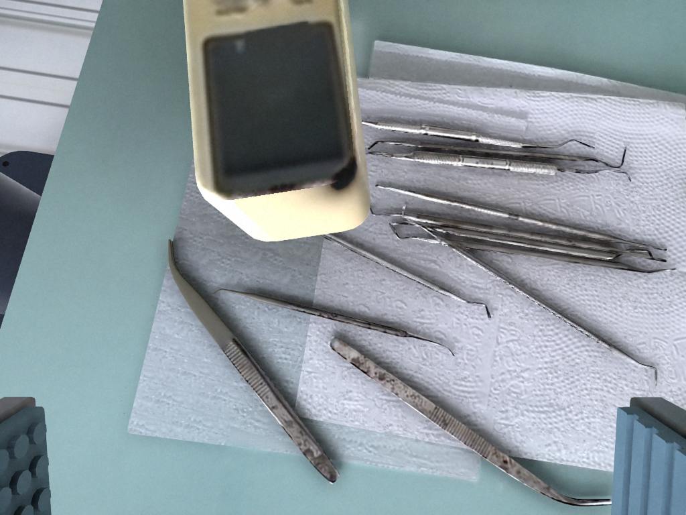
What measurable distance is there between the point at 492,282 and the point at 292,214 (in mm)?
176

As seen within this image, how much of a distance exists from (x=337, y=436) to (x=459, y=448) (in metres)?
0.07

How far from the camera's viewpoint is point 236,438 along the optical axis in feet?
0.84

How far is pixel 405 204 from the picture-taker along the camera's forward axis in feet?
0.94

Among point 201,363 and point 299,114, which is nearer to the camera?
point 299,114

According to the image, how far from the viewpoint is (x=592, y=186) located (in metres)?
0.29

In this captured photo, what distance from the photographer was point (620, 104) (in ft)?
1.00

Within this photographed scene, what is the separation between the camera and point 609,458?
25.8 cm

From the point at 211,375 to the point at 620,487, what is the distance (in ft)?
0.74

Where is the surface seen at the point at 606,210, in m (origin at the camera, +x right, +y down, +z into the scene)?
(0.157, -0.028, 0.290)

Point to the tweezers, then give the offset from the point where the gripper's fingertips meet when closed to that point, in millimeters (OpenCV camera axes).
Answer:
(242,367), offset (-52, 27, 171)

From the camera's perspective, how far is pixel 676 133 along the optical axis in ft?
0.99

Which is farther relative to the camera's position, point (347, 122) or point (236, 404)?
point (236, 404)

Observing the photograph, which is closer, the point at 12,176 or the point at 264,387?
the point at 264,387

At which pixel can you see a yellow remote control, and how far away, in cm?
[266,53], 13.8 cm

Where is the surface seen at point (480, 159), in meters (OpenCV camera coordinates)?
(0.082, -0.058, 0.288)

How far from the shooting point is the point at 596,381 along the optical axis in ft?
0.88

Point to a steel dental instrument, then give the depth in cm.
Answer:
(449, 160), 28.8 cm

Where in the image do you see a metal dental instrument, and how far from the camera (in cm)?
(512,233), 28.1 cm

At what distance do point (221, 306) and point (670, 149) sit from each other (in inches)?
11.34

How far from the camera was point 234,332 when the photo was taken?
269mm
